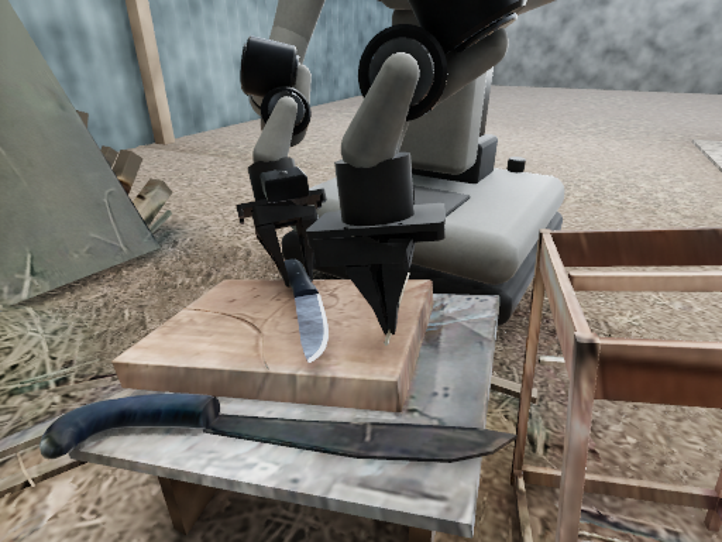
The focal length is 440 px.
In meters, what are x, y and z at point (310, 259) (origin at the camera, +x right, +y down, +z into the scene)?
(-0.058, -0.014, 0.511)

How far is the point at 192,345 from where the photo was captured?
44.0cm

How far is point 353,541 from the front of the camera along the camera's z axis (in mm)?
472

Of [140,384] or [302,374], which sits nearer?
[302,374]

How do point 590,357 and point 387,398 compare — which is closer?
point 590,357

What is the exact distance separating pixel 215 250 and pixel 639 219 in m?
1.242

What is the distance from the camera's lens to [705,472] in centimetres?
54.9

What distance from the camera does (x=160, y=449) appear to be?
0.354 meters

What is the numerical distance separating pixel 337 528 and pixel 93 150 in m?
0.944

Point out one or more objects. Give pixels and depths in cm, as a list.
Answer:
- grey slab (380,489): 29.1 cm
- steel knife (309,321): 41.7 cm

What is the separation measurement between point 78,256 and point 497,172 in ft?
3.114

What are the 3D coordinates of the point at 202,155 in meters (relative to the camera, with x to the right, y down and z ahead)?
(-0.740, -0.536, 2.042)

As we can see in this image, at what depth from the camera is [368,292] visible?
33.9 cm

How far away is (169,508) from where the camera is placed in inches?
18.26

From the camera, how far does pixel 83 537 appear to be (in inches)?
18.69

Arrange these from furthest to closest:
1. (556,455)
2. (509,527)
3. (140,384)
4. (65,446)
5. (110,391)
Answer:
1. (110,391)
2. (556,455)
3. (509,527)
4. (140,384)
5. (65,446)

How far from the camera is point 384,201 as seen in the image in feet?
1.018

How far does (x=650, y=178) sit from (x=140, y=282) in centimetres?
185.0
